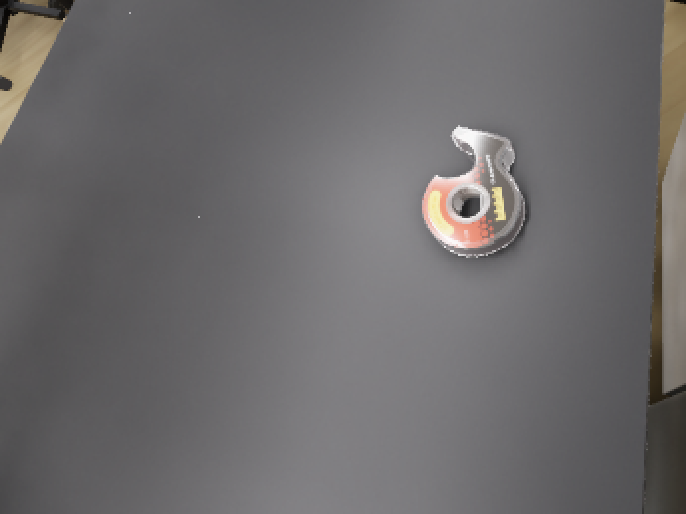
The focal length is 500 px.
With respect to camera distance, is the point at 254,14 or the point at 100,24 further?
the point at 100,24

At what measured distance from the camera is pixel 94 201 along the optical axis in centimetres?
51.7

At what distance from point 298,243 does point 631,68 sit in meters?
0.28

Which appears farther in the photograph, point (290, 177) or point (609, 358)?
point (290, 177)

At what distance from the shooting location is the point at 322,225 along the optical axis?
0.39 m

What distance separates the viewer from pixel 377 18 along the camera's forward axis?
44.0cm

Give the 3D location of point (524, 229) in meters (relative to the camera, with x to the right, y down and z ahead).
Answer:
(0.123, -0.020, 0.325)

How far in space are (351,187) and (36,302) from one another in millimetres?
329

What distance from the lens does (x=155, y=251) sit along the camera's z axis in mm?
460

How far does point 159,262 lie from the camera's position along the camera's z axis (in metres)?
0.45

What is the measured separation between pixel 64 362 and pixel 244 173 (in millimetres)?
224

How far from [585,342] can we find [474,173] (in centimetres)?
12.9

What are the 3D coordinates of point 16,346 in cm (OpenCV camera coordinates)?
(-29.7, 7.9, 49.3)

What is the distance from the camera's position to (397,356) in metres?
0.34

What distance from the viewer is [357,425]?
0.33 meters

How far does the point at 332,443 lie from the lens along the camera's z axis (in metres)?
0.34

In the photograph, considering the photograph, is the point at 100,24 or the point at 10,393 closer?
the point at 10,393

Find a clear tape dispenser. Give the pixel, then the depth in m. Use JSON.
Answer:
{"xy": [488, 235], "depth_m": 0.318}
